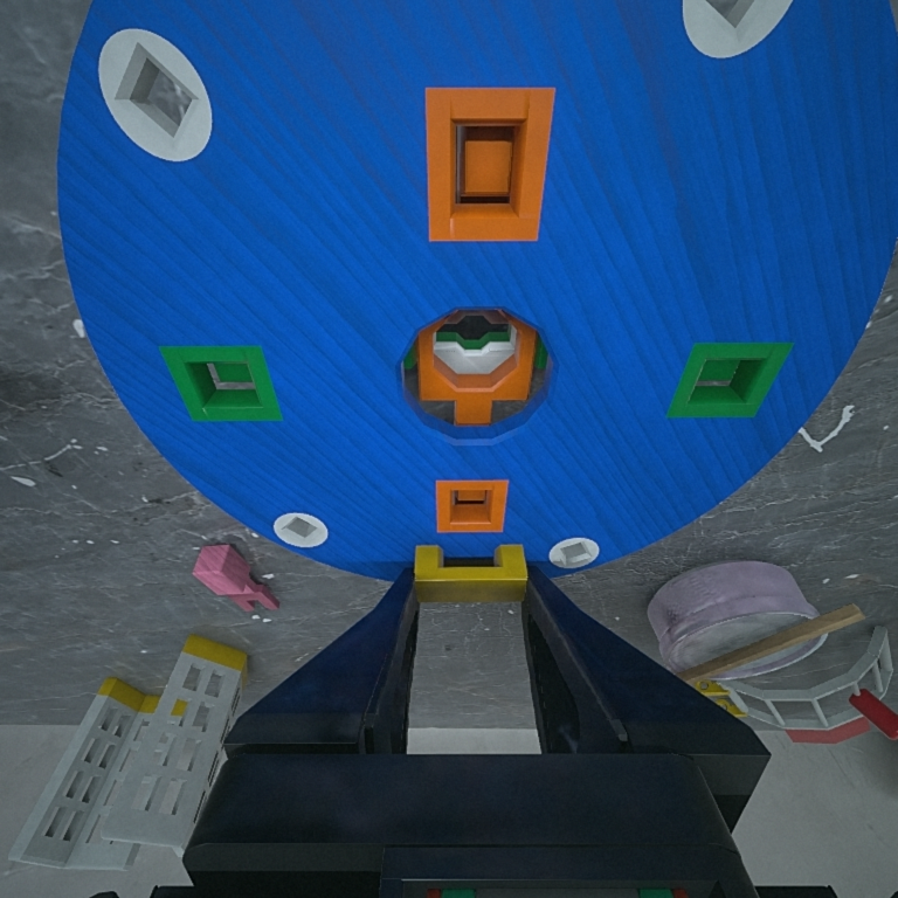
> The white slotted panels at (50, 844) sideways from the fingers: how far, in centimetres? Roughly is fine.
27 cm left
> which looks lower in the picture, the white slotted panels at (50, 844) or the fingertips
The white slotted panels at (50, 844)
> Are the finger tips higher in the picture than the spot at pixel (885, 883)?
Yes
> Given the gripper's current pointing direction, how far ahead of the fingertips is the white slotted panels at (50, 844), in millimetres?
About 41 mm
